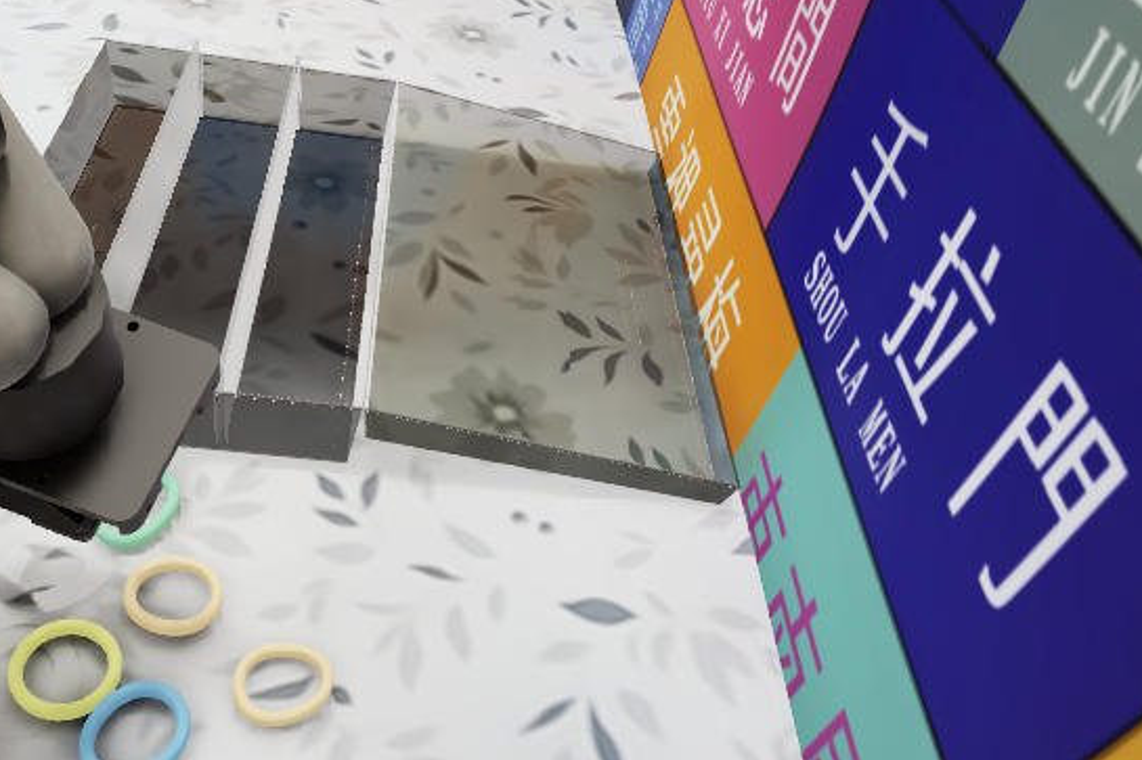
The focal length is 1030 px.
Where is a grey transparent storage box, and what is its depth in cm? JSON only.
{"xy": [503, 252], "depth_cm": 63.1}
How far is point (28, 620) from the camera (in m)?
0.428
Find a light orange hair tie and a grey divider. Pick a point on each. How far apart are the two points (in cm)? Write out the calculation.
Light orange hair tie: at (139, 612), depth: about 43.0 cm
Grey divider: at (124, 277), depth: about 54.2 cm
Offset across the image: about 14.9 cm
Depth offset = 54.2 - 43.0 = 11.2 cm
Distance = sqrt(offset across the image^2 + depth offset^2) = sqrt(14.9^2 + 11.2^2) = 18.6 cm
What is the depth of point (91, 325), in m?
0.286
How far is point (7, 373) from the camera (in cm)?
26.6
